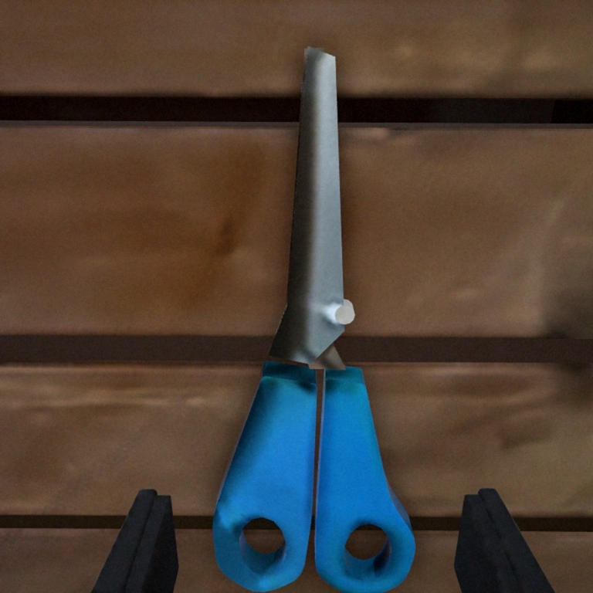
The segment joining the blue scissors @ (266, 486) and pixel (322, 420) has a length of 26 mm.
Measured from the camera, pixel (463, 509) is 119 mm away.
The image puts the blue scissors @ (266, 486) at a depth of 152 mm.
